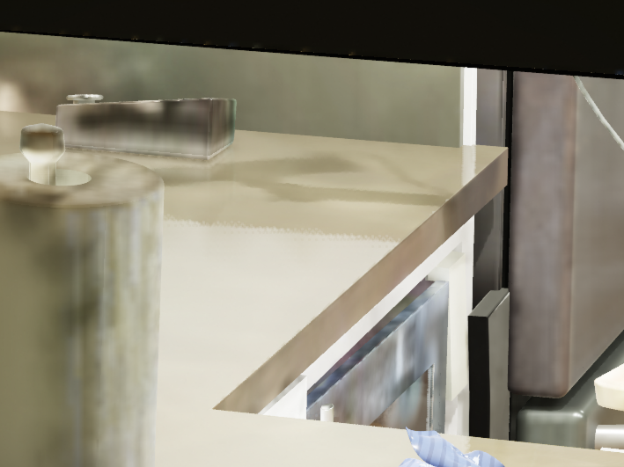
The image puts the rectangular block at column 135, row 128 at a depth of 3.81 m.
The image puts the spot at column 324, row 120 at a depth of 3.90 m.
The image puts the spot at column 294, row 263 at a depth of 3.43 m.
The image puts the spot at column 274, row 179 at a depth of 3.73 m.
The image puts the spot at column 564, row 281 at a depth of 3.92 m.
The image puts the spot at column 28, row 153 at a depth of 2.44 m.
